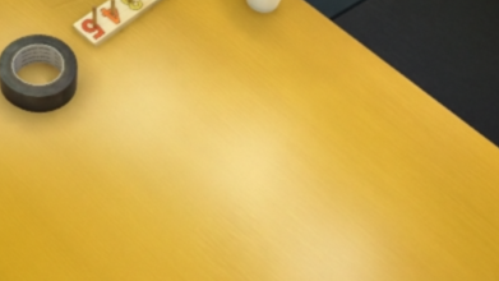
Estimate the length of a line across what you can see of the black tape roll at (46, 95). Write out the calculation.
Actual size ≈ 12.7 cm
Opposite edges: (37, 34), (37, 112)
Size in pixels = 112 - 34 = 78 px
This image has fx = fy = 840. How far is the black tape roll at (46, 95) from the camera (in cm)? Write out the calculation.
Distance = focal length * actual size / size in pixels = 840 * 12.7 / 78 = 136.8 cm
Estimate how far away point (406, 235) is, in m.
1.30
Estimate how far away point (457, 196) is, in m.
1.36
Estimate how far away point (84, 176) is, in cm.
126.0
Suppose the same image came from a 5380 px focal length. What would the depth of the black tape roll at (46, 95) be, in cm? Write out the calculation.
Distance = focal length * actual size / size in pixels = 5380 * 12.7 / 78 = 876.0 cm
